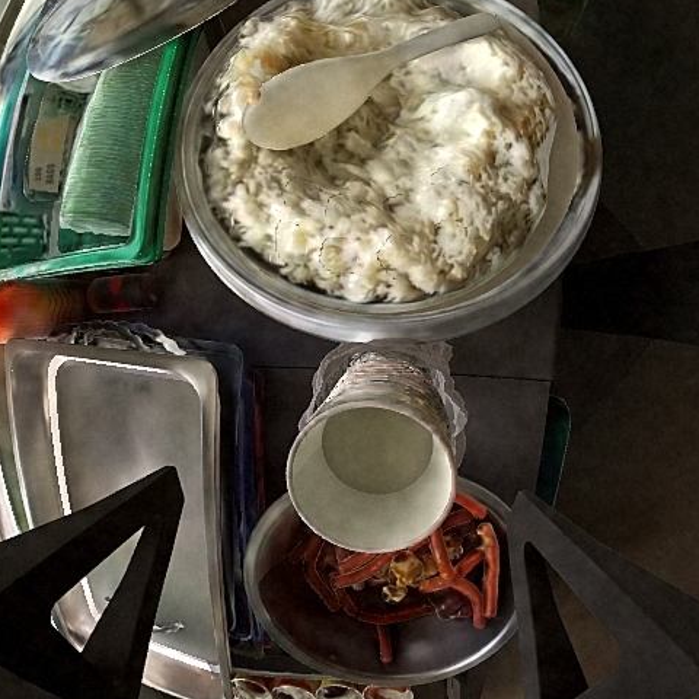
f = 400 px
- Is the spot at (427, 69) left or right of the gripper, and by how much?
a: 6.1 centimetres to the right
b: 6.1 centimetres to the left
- a
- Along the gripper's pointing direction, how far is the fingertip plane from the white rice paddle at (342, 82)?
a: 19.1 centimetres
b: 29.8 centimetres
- b
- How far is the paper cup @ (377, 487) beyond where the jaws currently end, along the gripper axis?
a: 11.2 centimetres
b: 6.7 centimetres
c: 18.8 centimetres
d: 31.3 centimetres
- a
